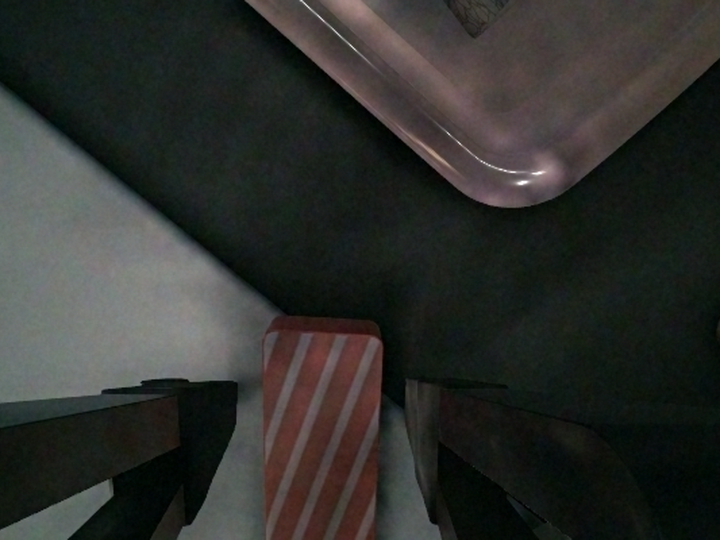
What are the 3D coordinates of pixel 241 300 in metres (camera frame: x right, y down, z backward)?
(-0.027, 0.007, -0.102)

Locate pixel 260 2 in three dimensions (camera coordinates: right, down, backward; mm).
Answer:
(-19, -50, -85)

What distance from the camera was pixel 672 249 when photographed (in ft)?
0.361

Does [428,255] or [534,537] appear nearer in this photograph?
[534,537]

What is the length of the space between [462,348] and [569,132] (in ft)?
0.179

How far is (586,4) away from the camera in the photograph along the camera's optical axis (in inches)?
3.79

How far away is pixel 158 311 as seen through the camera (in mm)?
102

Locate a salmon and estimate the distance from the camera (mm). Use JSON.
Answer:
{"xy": [319, 455], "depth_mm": 96}

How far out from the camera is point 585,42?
98 mm

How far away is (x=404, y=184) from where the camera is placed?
106 mm

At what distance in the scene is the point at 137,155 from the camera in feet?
0.337

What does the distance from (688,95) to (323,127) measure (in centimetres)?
8.3

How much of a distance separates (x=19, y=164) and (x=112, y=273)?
0.096 ft

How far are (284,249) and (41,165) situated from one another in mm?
54

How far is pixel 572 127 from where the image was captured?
9.2 cm

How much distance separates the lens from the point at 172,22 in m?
0.098

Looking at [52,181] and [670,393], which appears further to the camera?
[670,393]
